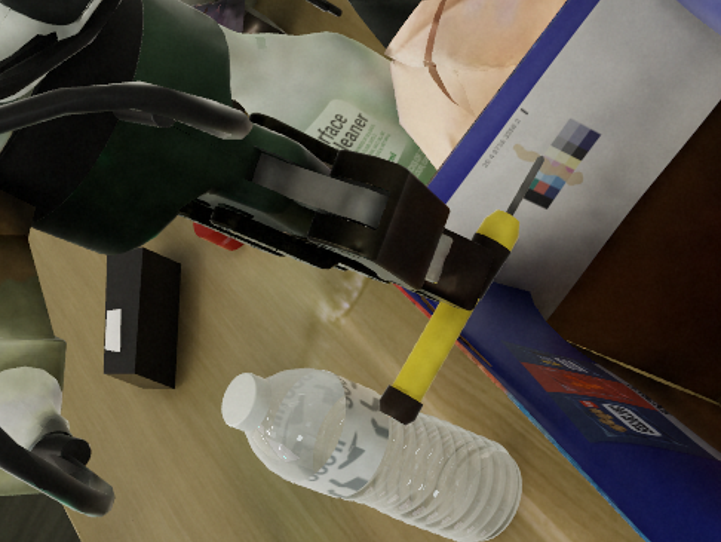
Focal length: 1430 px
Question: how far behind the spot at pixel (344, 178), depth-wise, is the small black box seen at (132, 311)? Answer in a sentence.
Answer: My estimate is 775mm.

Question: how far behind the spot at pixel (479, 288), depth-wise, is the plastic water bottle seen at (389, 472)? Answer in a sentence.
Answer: My estimate is 278mm.

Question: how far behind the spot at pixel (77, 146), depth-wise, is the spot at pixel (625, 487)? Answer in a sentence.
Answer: My estimate is 114mm.

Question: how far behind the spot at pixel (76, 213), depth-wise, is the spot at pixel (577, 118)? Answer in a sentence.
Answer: My estimate is 215mm.

